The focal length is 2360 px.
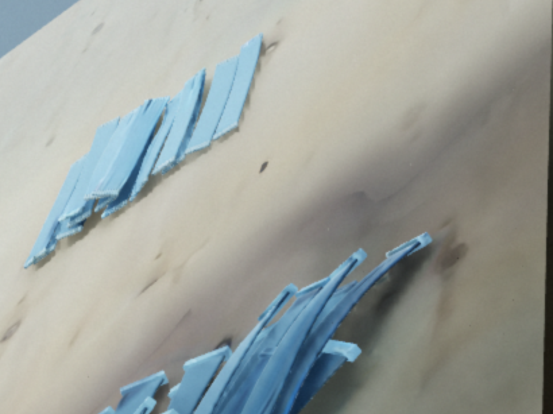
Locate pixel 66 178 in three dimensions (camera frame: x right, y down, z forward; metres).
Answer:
(-0.083, -0.011, 0.932)

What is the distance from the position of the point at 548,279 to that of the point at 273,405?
71 millimetres

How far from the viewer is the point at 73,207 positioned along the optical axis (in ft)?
2.848

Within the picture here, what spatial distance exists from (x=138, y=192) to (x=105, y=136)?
0.264 ft

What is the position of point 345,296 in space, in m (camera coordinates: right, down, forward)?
(0.018, 0.023, 0.601)

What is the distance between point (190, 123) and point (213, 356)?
25.3 cm

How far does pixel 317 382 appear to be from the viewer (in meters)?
0.571

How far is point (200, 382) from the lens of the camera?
0.630 meters

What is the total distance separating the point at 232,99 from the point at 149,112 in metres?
0.057

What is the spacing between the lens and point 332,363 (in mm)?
573

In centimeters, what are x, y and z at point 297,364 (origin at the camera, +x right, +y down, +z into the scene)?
(0.5, 3.8, 57.6)

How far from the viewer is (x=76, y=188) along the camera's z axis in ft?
2.906

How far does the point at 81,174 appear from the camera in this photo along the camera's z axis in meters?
0.897

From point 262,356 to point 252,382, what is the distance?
10 mm

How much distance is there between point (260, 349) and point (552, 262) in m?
0.087

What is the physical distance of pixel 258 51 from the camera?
0.899 m

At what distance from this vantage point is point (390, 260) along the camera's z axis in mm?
609

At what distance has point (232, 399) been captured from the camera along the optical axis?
58.3 cm
